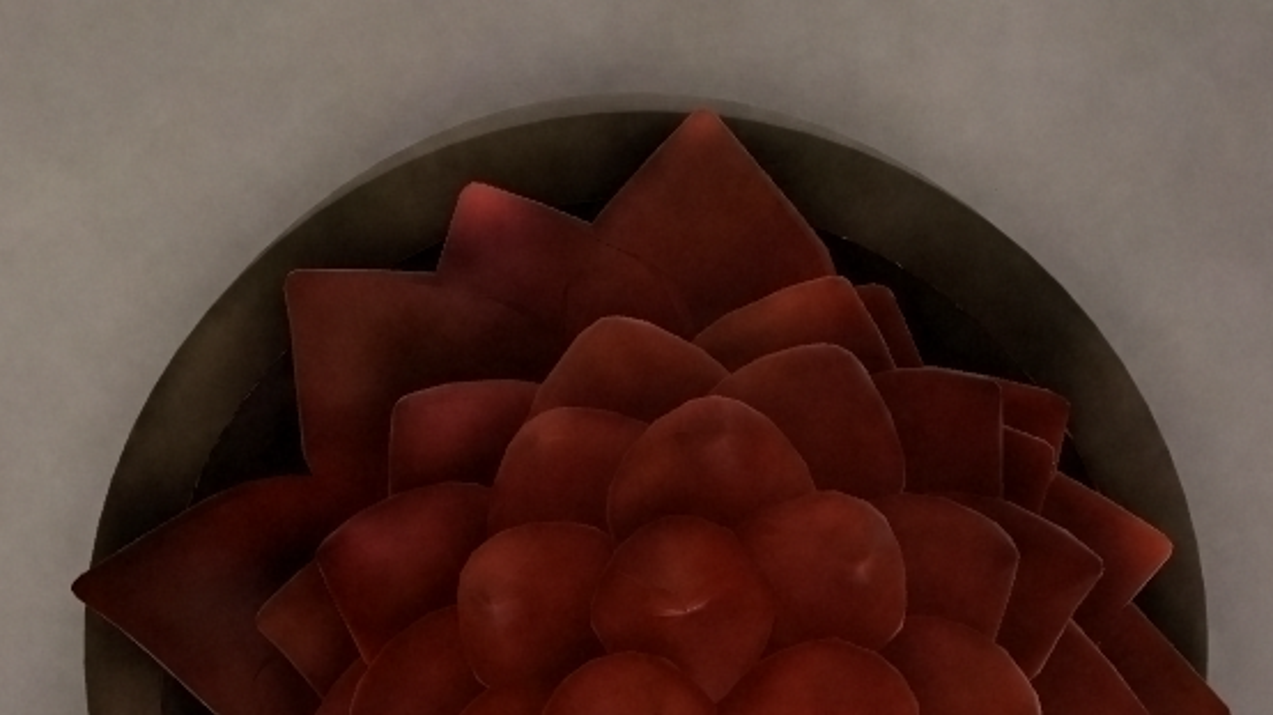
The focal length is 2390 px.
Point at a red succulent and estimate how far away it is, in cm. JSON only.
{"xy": [596, 610], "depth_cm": 11.4}
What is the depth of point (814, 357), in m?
0.11
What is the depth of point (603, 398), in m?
0.12
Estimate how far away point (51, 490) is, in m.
0.18
